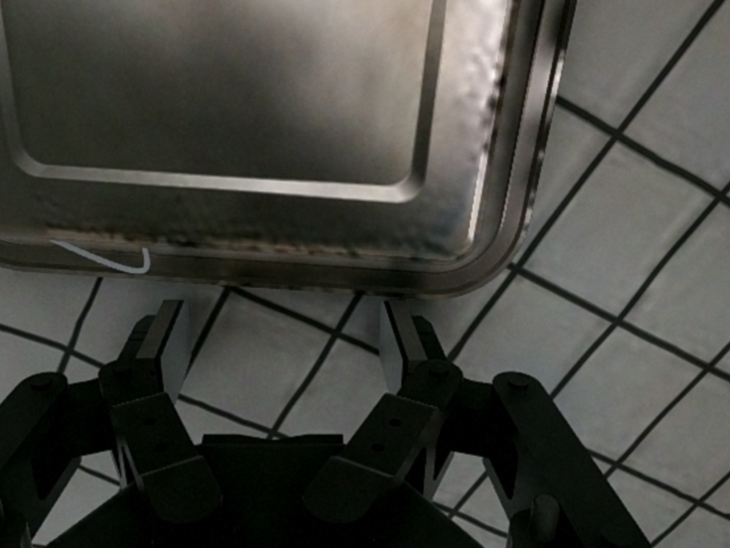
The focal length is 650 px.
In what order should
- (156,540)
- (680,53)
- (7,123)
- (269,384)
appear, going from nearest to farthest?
1. (156,540)
2. (7,123)
3. (680,53)
4. (269,384)

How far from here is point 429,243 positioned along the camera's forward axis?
18.1 cm

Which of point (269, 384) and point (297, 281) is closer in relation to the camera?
point (297, 281)

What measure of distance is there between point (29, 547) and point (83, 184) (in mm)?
89

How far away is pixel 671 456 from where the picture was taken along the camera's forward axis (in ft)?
0.796

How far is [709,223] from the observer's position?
20.3 centimetres

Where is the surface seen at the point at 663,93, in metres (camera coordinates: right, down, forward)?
(0.081, -0.049, 0.184)

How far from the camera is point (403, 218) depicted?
0.177 metres

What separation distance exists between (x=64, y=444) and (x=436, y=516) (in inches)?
3.65

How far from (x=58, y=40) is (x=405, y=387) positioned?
0.119 meters

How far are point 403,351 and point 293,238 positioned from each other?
0.043m

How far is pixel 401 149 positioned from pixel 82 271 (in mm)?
104

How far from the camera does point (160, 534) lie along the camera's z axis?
0.111 meters

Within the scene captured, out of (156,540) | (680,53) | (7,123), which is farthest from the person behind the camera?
(680,53)

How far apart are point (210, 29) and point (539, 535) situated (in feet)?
0.429

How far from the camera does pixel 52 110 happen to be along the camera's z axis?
0.159 m

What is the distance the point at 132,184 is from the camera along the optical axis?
6.62 inches

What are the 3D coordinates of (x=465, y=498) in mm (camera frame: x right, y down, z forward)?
(37, 83, 248)

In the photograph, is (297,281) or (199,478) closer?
(199,478)

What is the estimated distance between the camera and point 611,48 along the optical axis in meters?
0.177

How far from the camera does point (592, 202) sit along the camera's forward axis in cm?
19.8

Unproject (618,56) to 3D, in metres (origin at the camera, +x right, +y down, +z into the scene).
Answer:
(0.067, -0.058, 0.178)

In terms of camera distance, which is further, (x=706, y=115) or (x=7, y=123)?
(x=706, y=115)
